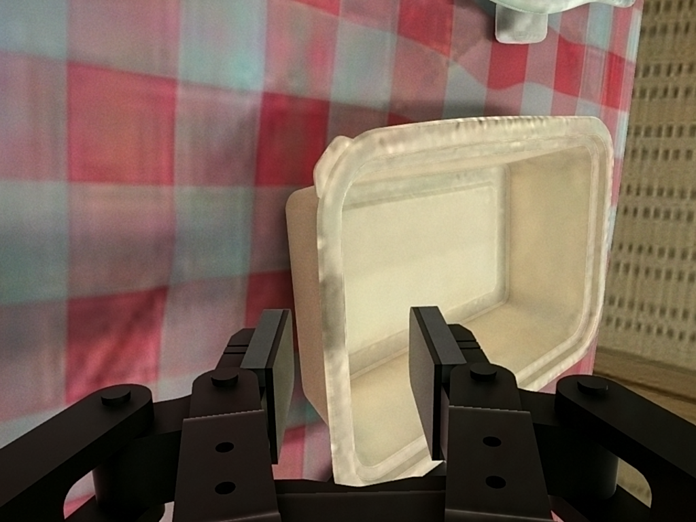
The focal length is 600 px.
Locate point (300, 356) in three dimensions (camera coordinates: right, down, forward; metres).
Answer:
(-0.017, 0.035, 0.223)

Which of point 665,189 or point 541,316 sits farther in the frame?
point 665,189

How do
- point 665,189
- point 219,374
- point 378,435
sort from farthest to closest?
point 665,189 > point 378,435 > point 219,374

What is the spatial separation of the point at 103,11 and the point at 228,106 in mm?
45

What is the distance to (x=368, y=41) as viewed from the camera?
0.23 m

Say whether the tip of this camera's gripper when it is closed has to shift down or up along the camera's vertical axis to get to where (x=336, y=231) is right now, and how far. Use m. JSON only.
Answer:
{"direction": "up", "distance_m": 0.031}

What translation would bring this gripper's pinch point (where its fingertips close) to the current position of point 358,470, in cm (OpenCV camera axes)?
(0.3, 4.6, 4.6)

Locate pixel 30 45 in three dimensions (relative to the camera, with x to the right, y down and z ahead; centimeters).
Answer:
(-7.8, -5.3, 14.8)

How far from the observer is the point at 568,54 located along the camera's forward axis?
0.33m

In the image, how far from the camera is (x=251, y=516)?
69 mm

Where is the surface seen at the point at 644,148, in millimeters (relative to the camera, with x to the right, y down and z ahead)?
(326, -124, 663)

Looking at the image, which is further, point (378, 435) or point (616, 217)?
point (616, 217)

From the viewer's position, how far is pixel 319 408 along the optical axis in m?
0.22

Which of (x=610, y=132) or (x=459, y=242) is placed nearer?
(x=459, y=242)

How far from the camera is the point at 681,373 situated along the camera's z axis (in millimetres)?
659

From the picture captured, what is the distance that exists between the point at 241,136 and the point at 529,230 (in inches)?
6.66

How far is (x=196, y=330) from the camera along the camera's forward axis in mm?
196

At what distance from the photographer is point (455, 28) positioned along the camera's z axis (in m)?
0.26

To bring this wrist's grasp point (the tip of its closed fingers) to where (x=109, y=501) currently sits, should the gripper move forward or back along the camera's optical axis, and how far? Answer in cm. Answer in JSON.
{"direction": "back", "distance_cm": 4.7}

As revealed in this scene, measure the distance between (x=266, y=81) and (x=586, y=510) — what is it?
15.4 centimetres

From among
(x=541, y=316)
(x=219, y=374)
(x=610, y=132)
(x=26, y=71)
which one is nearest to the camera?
(x=219, y=374)

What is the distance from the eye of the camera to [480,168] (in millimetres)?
285

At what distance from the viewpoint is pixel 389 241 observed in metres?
0.25

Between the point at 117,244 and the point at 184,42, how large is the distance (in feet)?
0.20

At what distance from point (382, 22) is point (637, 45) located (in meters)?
0.24

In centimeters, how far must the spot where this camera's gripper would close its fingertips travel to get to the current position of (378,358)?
10.7

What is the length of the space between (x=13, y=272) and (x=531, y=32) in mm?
227
